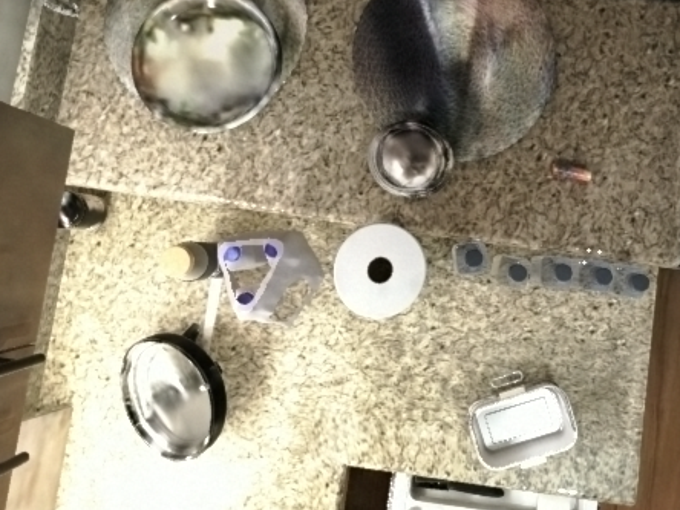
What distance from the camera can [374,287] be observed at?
1.03 meters

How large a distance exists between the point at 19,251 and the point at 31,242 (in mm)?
21

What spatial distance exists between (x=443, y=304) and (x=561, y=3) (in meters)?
0.62

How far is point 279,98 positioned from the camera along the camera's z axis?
3.996 ft

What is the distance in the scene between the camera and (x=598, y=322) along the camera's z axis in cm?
125.9

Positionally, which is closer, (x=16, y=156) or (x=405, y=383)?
(x=16, y=156)

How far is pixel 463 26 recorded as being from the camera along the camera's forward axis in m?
1.17

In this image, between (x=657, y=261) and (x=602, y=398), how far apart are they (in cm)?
30.2

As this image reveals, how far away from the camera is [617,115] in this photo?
1.14 meters

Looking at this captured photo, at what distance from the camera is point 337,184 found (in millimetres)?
1205

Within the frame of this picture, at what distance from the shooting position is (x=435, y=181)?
1.15m

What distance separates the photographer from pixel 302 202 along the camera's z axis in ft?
3.98

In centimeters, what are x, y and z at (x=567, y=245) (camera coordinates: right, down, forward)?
(41.4, -1.6, 115.3)

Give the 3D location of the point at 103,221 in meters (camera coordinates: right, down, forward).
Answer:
(-0.461, -0.071, 1.361)

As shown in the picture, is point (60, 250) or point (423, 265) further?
point (60, 250)

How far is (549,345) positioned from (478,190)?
0.35 m

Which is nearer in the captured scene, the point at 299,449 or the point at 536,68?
the point at 536,68
